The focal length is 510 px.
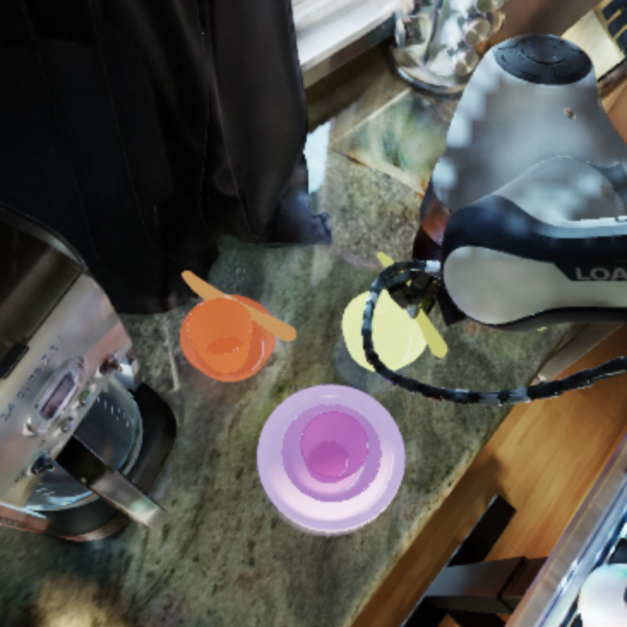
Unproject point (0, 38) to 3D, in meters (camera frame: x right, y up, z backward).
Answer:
(-0.257, 0.226, -0.474)

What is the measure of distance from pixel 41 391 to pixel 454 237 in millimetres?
299

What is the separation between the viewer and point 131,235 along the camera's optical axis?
70.4 centimetres

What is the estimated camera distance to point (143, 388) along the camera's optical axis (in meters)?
0.64

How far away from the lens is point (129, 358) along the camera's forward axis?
1.769 ft

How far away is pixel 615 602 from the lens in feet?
1.86

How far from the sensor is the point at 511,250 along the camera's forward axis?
1.025 feet

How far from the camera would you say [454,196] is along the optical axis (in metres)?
0.44

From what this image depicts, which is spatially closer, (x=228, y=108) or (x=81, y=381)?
(x=81, y=381)

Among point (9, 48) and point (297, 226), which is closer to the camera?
point (9, 48)

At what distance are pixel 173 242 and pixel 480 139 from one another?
499mm

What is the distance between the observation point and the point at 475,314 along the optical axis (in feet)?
1.18

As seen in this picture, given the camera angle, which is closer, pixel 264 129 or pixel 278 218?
pixel 264 129

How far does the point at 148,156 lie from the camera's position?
2.227 ft

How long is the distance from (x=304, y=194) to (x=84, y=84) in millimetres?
371

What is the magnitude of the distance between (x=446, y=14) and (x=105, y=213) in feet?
2.19

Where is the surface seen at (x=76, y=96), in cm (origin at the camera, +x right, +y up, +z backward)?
(-23.2, 21.1, -54.9)
